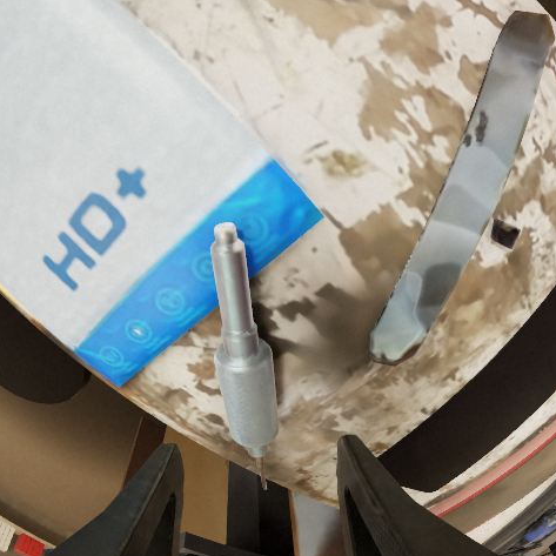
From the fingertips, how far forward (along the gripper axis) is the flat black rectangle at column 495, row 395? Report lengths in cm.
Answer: approximately 2.3 cm
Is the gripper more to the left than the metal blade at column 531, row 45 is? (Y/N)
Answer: Y
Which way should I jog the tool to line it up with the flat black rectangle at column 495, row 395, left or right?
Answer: right
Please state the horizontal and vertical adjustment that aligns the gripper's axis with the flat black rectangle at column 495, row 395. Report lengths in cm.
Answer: 10.6 cm right / 1.3 cm down
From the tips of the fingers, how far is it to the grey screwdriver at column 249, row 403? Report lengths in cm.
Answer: approximately 1.7 cm
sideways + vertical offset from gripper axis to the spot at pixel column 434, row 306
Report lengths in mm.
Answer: 57 mm right / 36 mm up
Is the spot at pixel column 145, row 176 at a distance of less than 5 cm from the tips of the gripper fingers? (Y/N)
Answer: N
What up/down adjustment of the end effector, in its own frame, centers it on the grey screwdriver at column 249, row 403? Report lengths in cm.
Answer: 1.5 cm up
